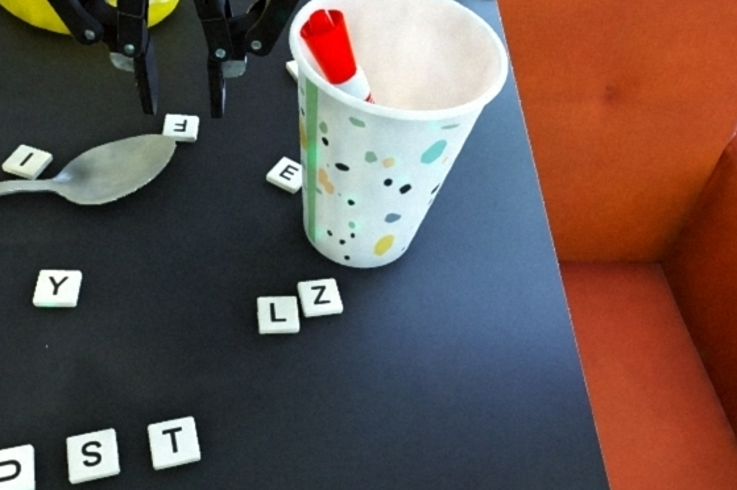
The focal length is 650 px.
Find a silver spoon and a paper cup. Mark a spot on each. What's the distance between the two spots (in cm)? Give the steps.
Silver spoon: pixel (77, 183), depth ~ 34.7 cm
Paper cup: pixel (425, 45), depth ~ 30.1 cm
Difference in the image plane ~ 18.7 cm
Depth difference = 34.7 - 30.1 = 4.6 cm
Straight-line distance = sqrt(difference in the image plane**2 + depth difference**2) = sqrt(18.7**2 + 4.6**2) = 19.3 cm
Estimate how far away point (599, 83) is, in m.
0.786
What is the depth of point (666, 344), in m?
0.876
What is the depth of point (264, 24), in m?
0.309
